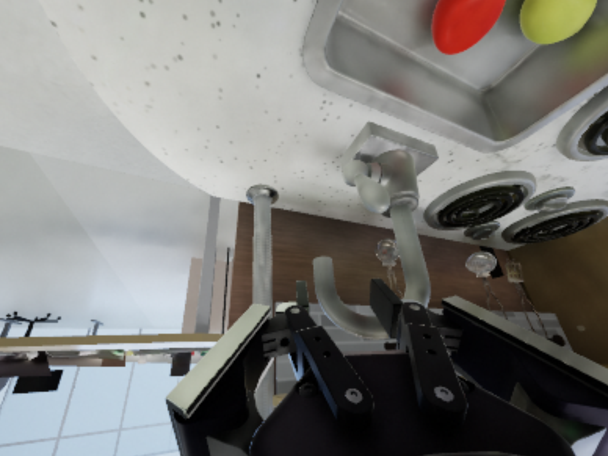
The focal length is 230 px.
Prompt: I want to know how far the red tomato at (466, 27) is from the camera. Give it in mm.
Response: 215 millimetres

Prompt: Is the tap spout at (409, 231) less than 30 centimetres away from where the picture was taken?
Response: yes

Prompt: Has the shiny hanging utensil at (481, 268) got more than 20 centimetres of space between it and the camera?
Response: yes

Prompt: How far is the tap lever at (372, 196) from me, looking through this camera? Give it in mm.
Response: 197 millimetres

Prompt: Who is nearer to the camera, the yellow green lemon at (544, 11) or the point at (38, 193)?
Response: the yellow green lemon at (544, 11)

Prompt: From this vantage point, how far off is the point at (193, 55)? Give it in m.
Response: 0.182 metres

